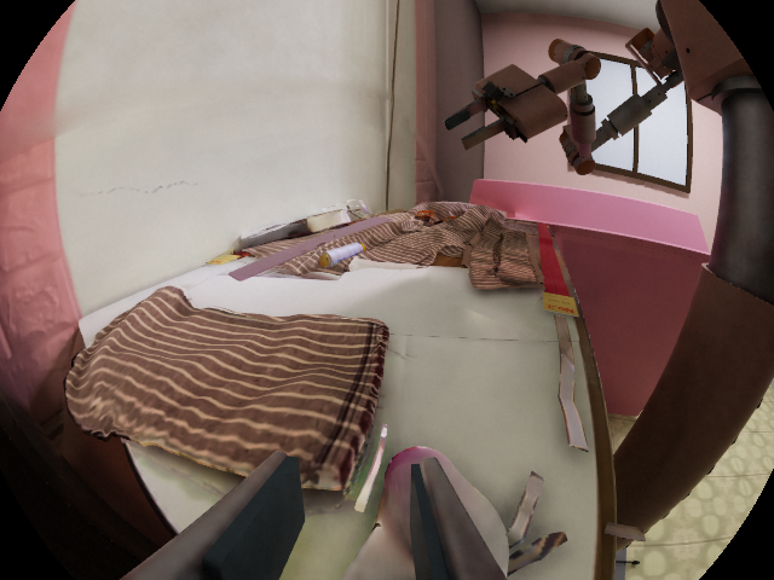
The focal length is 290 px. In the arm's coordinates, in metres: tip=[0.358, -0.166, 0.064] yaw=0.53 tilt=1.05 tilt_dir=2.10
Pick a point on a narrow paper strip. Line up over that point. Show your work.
Narrow paper strip: pixel (578, 438)
Spot straight below the gripper: (361, 529)
Offset right in the image ≈ 0.088 m
Offset up in the image ≈ 0.024 m
Image right, in the arm's axes = (cos(yaw), sin(yaw)) = (cos(0.53), sin(0.53)) = (0.863, 0.506)
Image up, in the arm's axes = (-sin(yaw), cos(yaw)) = (-0.506, 0.863)
Move = offset right · image right + offset up · image up = 0.088 · (0.863, 0.506) + 0.024 · (-0.506, 0.863) = (0.064, 0.065) m
Goal = tip + move = (0.358, -0.166) + (0.064, 0.065) = (0.422, -0.101) m
Distance to move = √(0.064² + 0.065²) = 0.091 m
Lined up before the move (within 0.02 m)? 0.091 ≥ 0.02, so no
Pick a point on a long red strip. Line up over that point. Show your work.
Long red strip: pixel (555, 293)
Spot straight below the gripper: (361, 529)
Offset right in the image ≈ 0.172 m
Offset up in the image ≈ 0.193 m
Image right, in the arm's axes = (cos(yaw), sin(yaw)) = (cos(0.53), sin(0.53)) = (0.863, 0.506)
Image up, in the arm's axes = (-sin(yaw), cos(yaw)) = (-0.506, 0.863)
Move = offset right · image right + offset up · image up = 0.172 · (0.863, 0.506) + 0.193 · (-0.506, 0.863) = (0.051, 0.254) m
Goal = tip + move = (0.358, -0.166) + (0.051, 0.254) = (0.409, 0.088) m
Distance to move = √(0.051² + 0.254²) = 0.259 m
Lined up before the move (within 0.02 m)? 0.259 ≥ 0.02, so no
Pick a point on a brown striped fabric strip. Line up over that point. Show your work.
Brown striped fabric strip: pixel (486, 259)
Spot straight below the gripper: (361, 529)
Offset right in the image ≈ 0.135 m
Offset up in the image ≈ 0.304 m
Image right, in the arm's axes = (cos(yaw), sin(yaw)) = (cos(0.53), sin(0.53)) = (0.863, 0.506)
Image up, in the arm's axes = (-sin(yaw), cos(yaw)) = (-0.506, 0.863)
Move = offset right · image right + offset up · image up = 0.135 · (0.863, 0.506) + 0.304 · (-0.506, 0.863) = (-0.037, 0.331) m
Goal = tip + move = (0.358, -0.166) + (-0.037, 0.331) = (0.321, 0.165) m
Distance to move = √((-0.037)² + 0.331²) = 0.333 m
Lined up before the move (within 0.02 m)? 0.333 ≥ 0.02, so no
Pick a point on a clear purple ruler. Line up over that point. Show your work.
Clear purple ruler: pixel (263, 265)
Spot straight below the gripper: (361, 529)
Offset right in the image ≈ -0.131 m
Offset up in the image ≈ 0.261 m
Image right, in the arm's axes = (cos(yaw), sin(yaw)) = (cos(0.53), sin(0.53)) = (0.863, 0.506)
Image up, in the arm's axes = (-sin(yaw), cos(yaw)) = (-0.506, 0.863)
Move = offset right · image right + offset up · image up = -0.131 · (0.863, 0.506) + 0.261 · (-0.506, 0.863) = (-0.245, 0.159) m
Goal = tip + move = (0.358, -0.166) + (-0.245, 0.159) = (0.113, -0.007) m
Distance to move = √((-0.245)² + 0.159²) = 0.292 m
Lined up before the move (within 0.02 m)? 0.292 ≥ 0.02, so no
